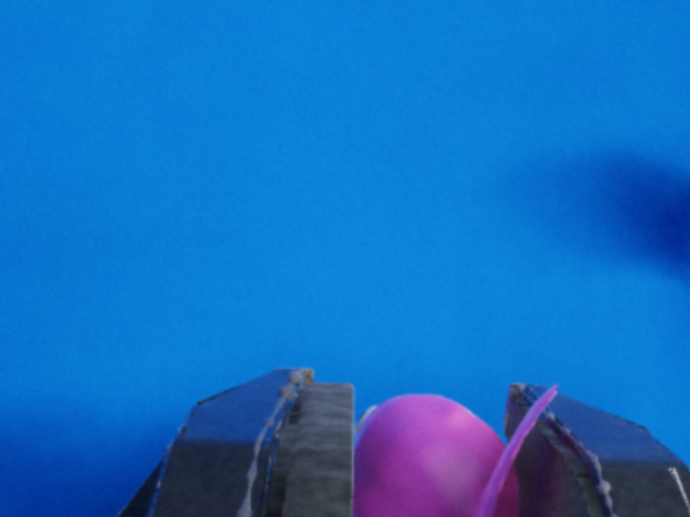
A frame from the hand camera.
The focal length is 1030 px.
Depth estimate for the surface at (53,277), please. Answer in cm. 13cm
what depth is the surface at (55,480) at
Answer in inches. 5in
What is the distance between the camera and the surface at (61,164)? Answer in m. 0.14m
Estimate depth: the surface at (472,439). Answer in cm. 9cm
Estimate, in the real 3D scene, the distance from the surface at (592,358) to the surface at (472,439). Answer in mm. 57mm
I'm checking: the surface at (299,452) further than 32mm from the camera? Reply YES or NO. YES
